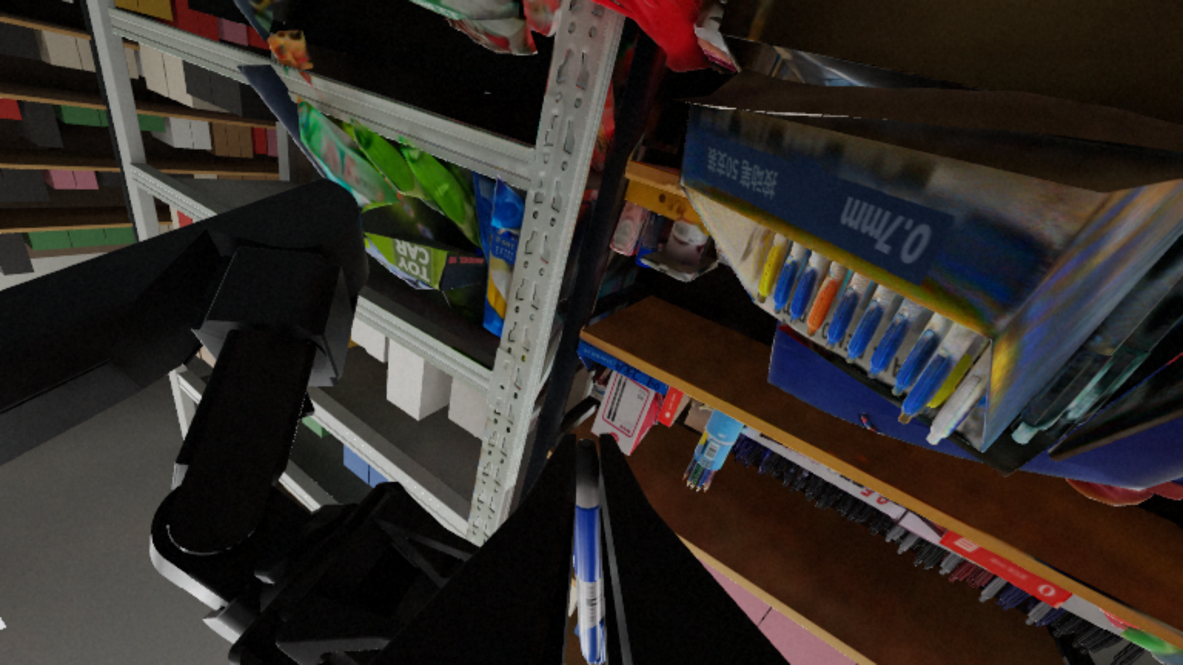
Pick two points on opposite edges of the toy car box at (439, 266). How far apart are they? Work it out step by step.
Real span ≈ 19.4 cm
Edges: (372, 243), (481, 280)
Span in the image = √((481 - 372)² + (280 - 243)²) = 115 px
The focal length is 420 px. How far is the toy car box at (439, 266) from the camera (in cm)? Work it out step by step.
Depth = focal length · real span / span in the image = 420 · 19.4 / 115 = 70.9 cm
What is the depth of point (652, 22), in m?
0.478
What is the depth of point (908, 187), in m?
0.140
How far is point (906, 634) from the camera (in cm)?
65.4
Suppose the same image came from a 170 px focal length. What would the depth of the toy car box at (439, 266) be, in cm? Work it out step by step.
Depth = focal length · real span / span in the image = 170 · 19.4 / 115 = 28.7 cm
